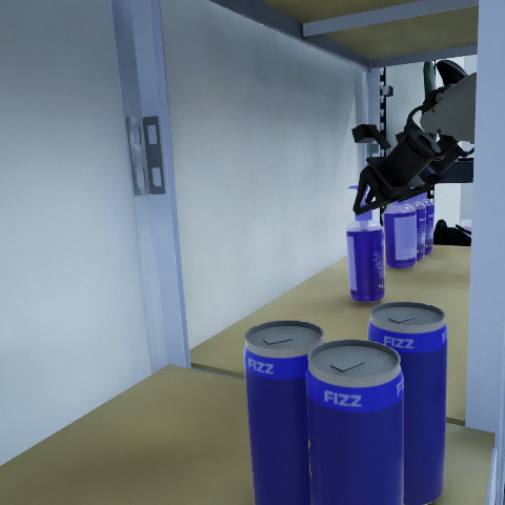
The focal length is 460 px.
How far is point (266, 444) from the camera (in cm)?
30.4
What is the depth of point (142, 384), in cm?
56.8
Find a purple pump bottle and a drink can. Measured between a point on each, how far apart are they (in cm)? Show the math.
Purple pump bottle: at (405, 223), depth ≈ 102.2 cm
Drink can: at (348, 401), depth ≈ 24.9 cm
Gap in the image plane ≈ 29.3 cm
Depth gap = 102.2 − 24.9 = 77.3 cm
Distance = √(gap in the image plane² + depth gap²) = √(29.3² + 77.3²) = 82.7 cm
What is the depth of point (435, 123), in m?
0.65
